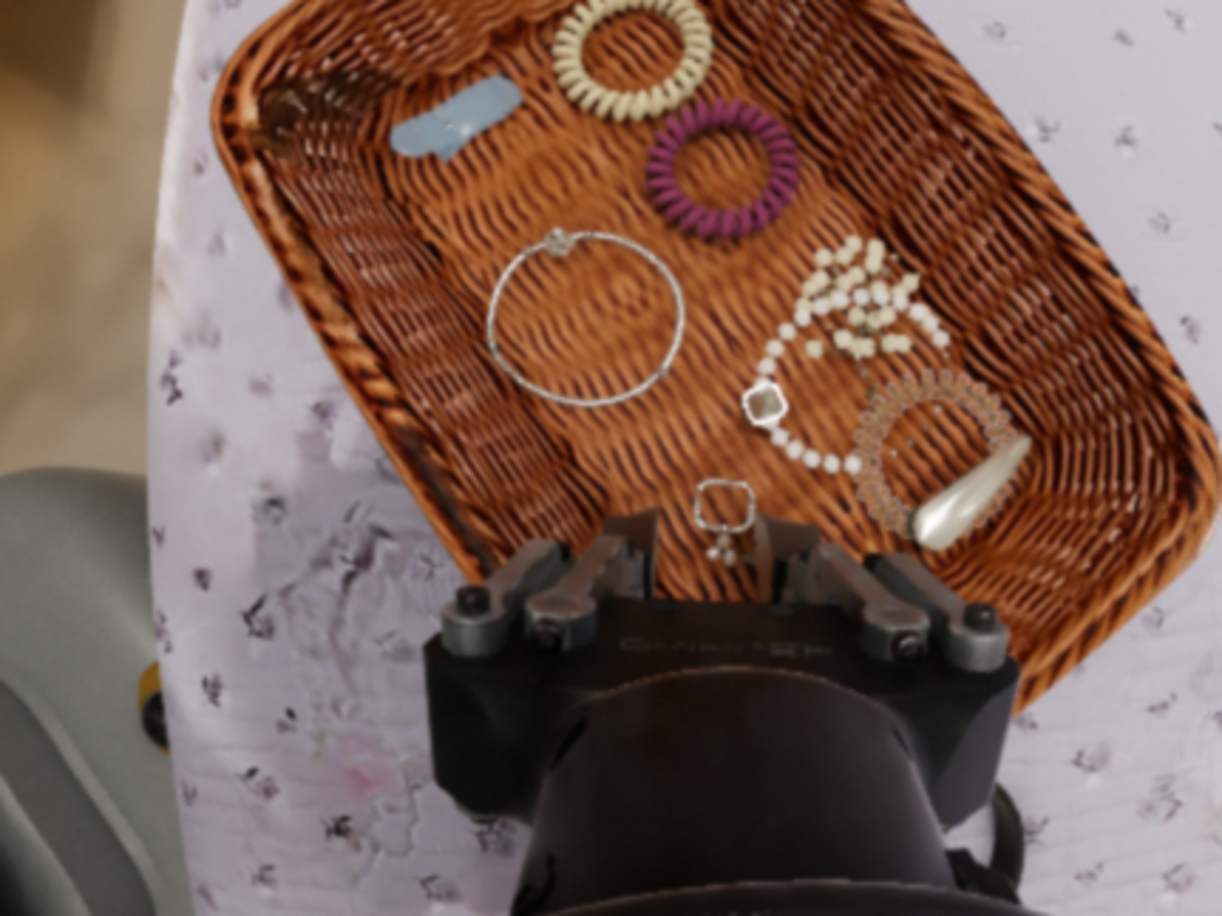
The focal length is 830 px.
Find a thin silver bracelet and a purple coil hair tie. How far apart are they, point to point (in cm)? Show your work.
Thin silver bracelet: at (568, 242), depth ≈ 25.8 cm
Purple coil hair tie: at (789, 157), depth ≈ 25.5 cm
Difference across the image ≈ 7.6 cm
Depth difference = 25.8 − 25.5 = 0.3 cm
Total distance = √(difference across the image² + depth difference²) = √(7.6² + 0.3²) = 7.6 cm
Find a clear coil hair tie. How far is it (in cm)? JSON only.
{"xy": [871, 489], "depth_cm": 25.2}
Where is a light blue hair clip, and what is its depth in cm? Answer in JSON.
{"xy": [446, 120], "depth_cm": 25.6}
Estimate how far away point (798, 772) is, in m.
0.07
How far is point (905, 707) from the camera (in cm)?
10.6
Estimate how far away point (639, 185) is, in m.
0.27
